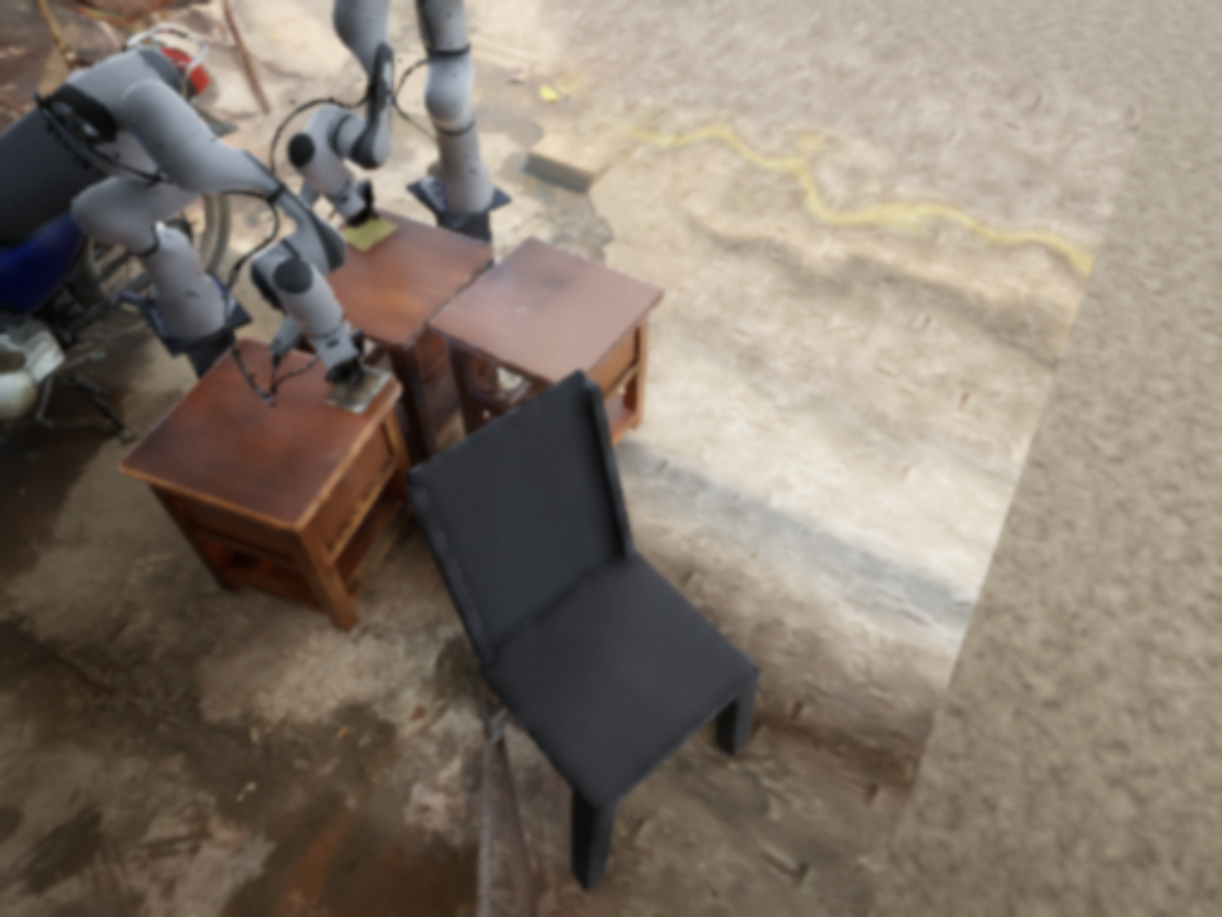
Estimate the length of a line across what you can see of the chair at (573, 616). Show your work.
True span ≈ 62.4 cm
Endpoints: (470, 433), (658, 767)
Span in pixels = √((658 - 470)² + (767 - 433)²) = 383 px
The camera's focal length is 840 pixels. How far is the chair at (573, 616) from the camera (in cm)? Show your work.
Distance = focal length × true span / span in pixels = 840 × 62.4 / 383 = 136.9 cm
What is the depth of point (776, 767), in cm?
176.3
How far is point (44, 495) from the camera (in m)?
2.177
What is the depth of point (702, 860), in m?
1.650
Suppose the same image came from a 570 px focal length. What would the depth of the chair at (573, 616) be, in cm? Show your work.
Distance = focal length × true span / span in pixels = 570 × 62.4 / 383 = 92.9 cm
